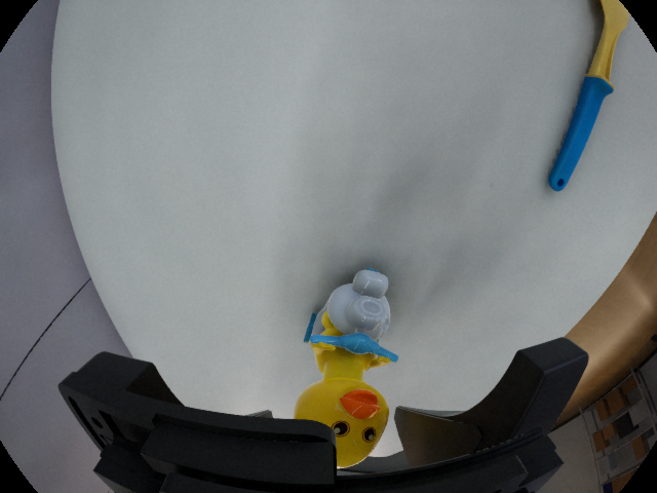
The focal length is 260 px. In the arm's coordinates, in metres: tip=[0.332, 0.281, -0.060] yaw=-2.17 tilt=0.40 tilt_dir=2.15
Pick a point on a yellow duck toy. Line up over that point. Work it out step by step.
Yellow duck toy: pixel (344, 365)
Going straight down, the gripper lands at: (337, 396)
Error right in the image ≈ 0.003 m
Error up in the image ≈ 0.018 m
Image right, in the arm's axes = (cos(yaw), sin(yaw)) = (cos(-2.17), sin(-2.17)) = (-0.564, -0.826)
Image up, in the arm's axes = (-sin(yaw), cos(yaw)) = (0.826, -0.564)
Move = error right * image right + error up * image up = 0.003 * (-0.564, -0.826) + 0.018 * (0.826, -0.564) = (0.013, -0.013) m
Goal = tip + move = (0.332, 0.281) + (0.013, -0.013) = (0.345, 0.268) m
Length of the move = sqrt(0.013^2 + (-0.013)^2) = 0.018 m
Already lined up (within 0.02 m)? 0.018 < 0.02, so yes
